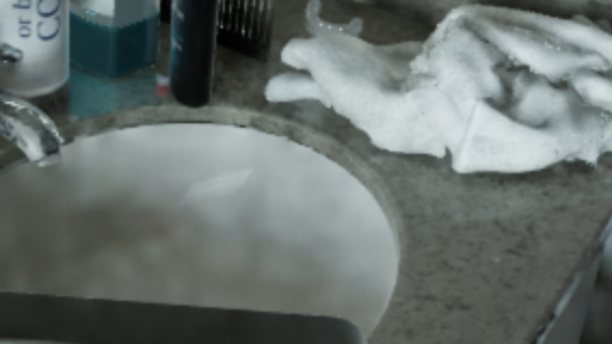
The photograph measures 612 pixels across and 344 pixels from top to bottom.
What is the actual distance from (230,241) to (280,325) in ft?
2.81

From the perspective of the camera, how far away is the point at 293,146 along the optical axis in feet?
4.19

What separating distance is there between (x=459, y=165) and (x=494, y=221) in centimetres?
6.5

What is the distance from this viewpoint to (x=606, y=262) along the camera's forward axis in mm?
1485

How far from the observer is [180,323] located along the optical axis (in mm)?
442

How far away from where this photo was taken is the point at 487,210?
118.6 cm

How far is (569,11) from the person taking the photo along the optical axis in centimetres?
134.7

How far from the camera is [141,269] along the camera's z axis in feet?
4.27

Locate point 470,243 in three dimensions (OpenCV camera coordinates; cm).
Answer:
(12.7, 5.5, 115.0)

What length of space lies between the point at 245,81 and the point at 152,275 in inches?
7.55

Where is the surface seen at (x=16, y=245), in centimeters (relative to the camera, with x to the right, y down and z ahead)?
(-24.8, 6.3, 124.8)

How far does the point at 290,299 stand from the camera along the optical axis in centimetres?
125.1

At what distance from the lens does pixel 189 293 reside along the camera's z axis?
1.28 metres

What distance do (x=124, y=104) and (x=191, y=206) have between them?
0.375 feet

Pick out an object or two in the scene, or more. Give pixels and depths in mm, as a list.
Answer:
- white towel (509, 126): 1203 mm
